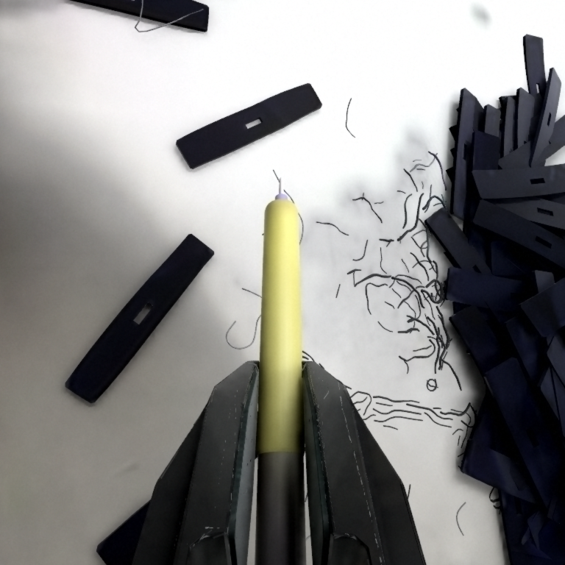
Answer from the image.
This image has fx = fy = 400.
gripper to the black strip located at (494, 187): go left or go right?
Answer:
Right, I think.
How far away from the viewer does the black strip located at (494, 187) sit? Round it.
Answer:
It's roughly 10 inches from the lens.
